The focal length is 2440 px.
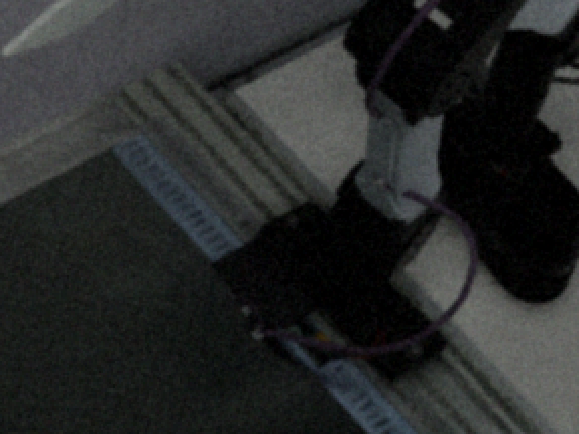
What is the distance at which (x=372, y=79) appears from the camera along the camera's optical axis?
1911mm

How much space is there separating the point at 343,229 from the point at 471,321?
0.175 meters

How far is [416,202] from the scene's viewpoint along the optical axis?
2127 millimetres

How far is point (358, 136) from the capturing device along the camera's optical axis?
2.406m

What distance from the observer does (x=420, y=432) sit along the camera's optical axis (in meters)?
2.198

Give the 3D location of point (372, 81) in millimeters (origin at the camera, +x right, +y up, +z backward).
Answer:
(65, 106, -1911)

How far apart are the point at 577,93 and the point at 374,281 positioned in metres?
0.415

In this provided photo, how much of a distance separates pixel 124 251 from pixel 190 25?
0.261 m

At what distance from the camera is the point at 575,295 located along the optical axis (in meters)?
2.342

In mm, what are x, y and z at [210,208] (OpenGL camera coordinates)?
(-74, 8, -2303)

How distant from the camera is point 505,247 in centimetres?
229.8

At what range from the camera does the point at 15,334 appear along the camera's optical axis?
2.168 metres

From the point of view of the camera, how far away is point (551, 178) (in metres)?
2.329

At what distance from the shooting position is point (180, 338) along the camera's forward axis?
7.232ft

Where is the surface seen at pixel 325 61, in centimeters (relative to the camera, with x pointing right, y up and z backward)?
(3.7, 15.6, -245.8)
